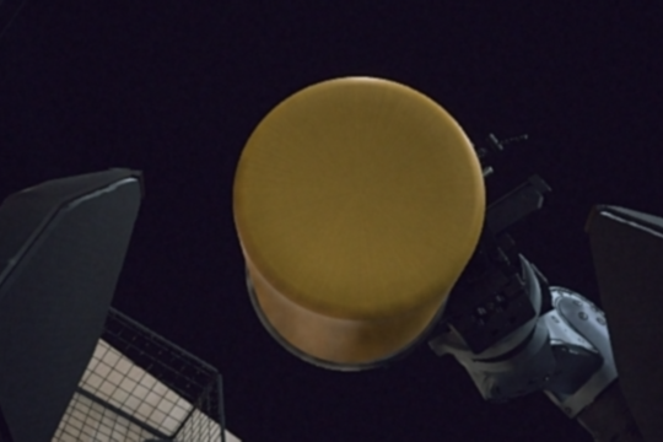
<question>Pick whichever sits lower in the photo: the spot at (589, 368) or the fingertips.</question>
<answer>the spot at (589, 368)</answer>
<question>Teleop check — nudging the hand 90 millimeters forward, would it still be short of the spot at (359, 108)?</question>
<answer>no</answer>
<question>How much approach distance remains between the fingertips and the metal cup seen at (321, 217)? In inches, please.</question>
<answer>0.7 inches</answer>
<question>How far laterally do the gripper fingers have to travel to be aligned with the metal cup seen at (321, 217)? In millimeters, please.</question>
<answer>11 millimeters left</answer>
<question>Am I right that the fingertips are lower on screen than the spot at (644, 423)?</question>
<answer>no</answer>
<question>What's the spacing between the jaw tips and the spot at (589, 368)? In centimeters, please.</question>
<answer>31.1 centimeters</answer>
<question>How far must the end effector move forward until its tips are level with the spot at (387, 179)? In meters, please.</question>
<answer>0.026 meters</answer>
